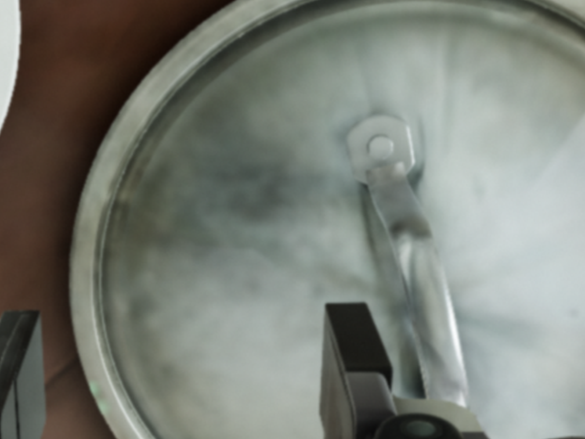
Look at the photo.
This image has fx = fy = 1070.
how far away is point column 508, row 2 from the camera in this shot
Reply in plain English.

Approximately 11.5 inches.

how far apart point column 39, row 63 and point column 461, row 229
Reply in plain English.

I get 4.9 inches.

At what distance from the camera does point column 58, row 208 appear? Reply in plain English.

Maybe 11.9 inches.

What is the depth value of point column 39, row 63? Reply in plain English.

Somewhere near 11.3 inches.

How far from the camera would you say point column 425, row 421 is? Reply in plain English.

Estimated at 5.9 inches.

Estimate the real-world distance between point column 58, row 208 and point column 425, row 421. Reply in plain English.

They're about 6.9 inches apart.

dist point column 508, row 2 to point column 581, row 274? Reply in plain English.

Approximately 3.2 inches.

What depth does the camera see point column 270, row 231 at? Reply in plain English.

That's 11.8 inches.

